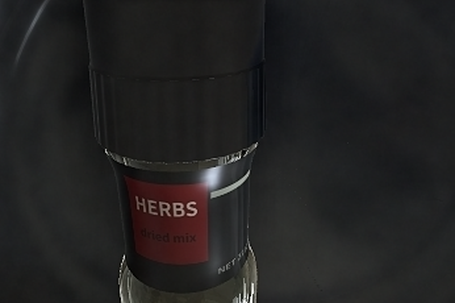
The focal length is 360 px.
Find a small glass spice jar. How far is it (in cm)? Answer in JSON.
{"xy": [183, 235], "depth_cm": 8.7}
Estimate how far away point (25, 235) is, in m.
0.123
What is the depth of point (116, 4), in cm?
6.7
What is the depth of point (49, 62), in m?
0.106
